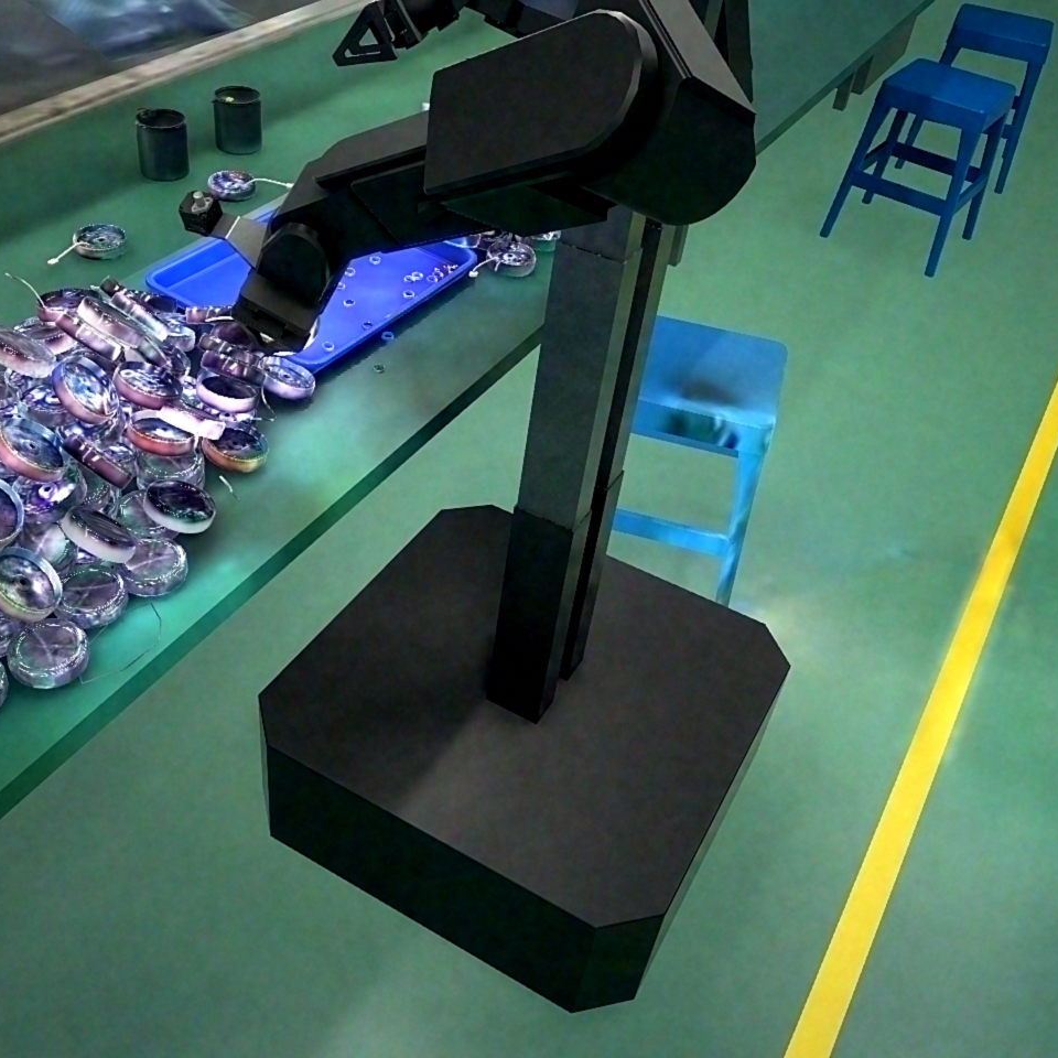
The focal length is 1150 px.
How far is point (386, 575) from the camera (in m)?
1.771
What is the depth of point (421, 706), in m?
1.581
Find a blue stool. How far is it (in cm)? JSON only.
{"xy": [698, 388], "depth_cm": 191.6}
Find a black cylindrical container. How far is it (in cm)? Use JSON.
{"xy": [160, 161], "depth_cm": 154.6}
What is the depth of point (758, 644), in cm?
173.0
